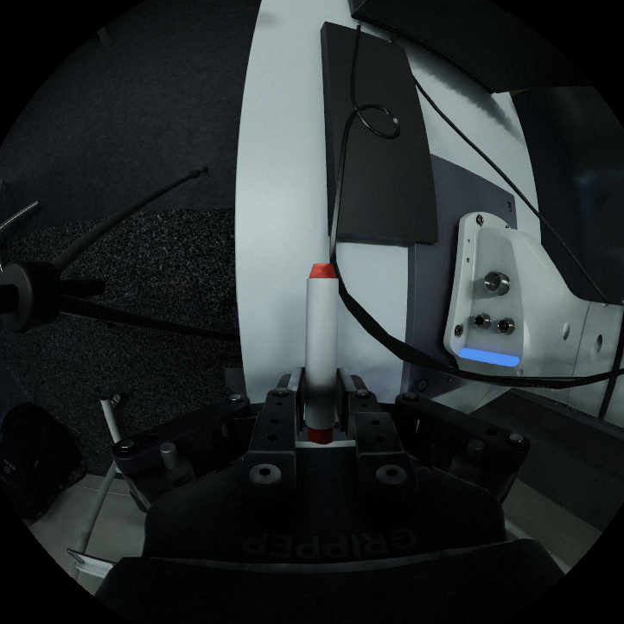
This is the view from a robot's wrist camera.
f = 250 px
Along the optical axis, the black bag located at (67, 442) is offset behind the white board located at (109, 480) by 3.6 inches.
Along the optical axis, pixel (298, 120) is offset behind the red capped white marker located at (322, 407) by 2.2 inches.
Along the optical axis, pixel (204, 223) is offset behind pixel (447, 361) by 21.3 inches.
